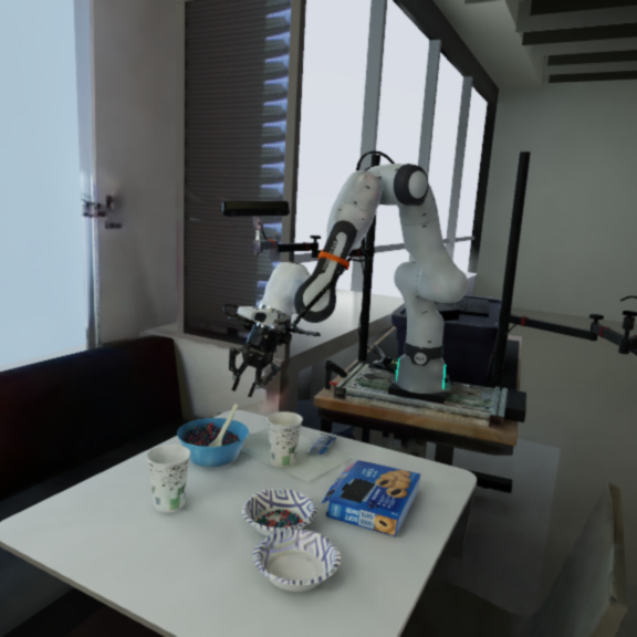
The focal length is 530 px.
what length is the paper cup seen at (x=171, y=477)
Round it.
Answer:
around 5 in
Planning a pinch grasp on the paper cup seen at (x=171, y=477): how wide is it? Round it.
Answer:
About 3 in across.
Given the empty patterned paper bowl seen at (x=291, y=564) and the blue snack box, return the one farther from the camera.
Answer:
the blue snack box
